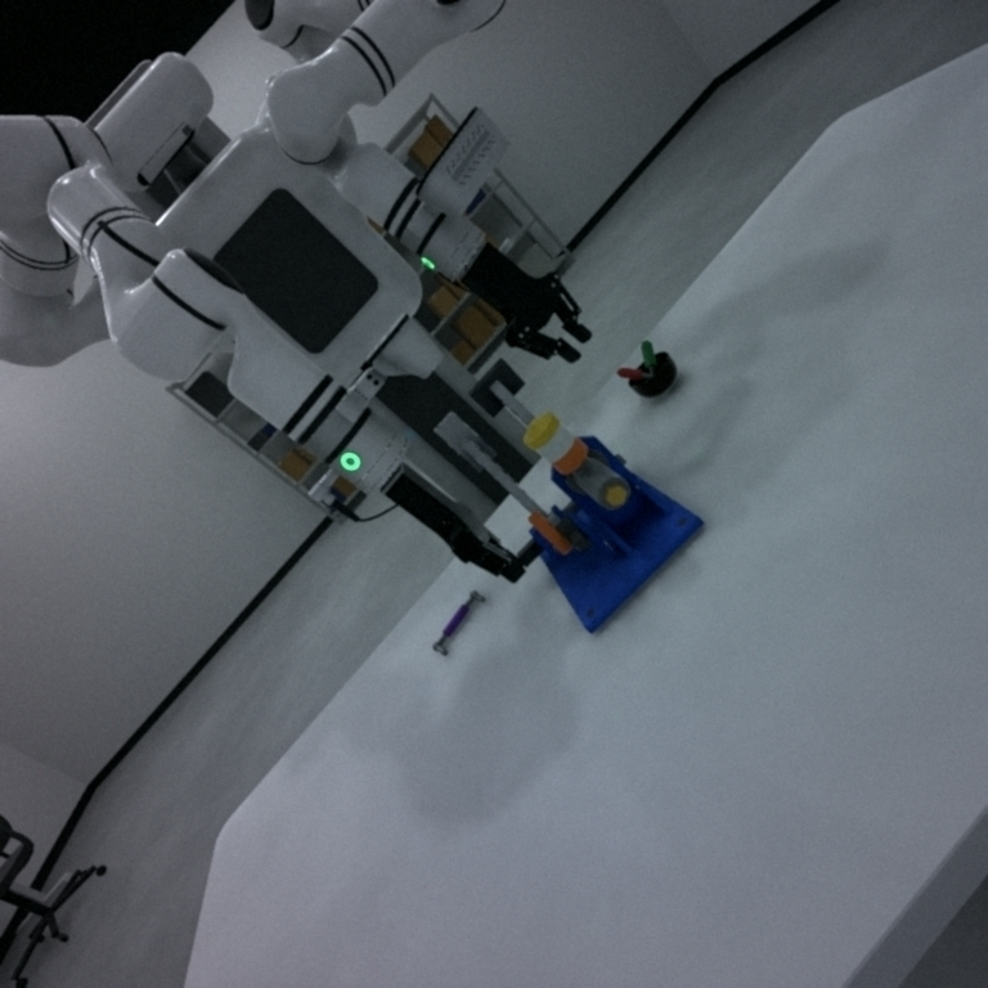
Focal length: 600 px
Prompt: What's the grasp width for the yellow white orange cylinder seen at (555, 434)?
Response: 0.027 m.

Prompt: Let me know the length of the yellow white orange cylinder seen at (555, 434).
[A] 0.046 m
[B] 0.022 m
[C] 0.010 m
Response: [A] 0.046 m

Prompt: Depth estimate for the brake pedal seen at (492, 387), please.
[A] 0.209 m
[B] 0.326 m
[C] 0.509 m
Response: [C] 0.509 m

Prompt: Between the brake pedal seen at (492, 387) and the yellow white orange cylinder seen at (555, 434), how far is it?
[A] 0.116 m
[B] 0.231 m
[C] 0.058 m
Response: [A] 0.116 m

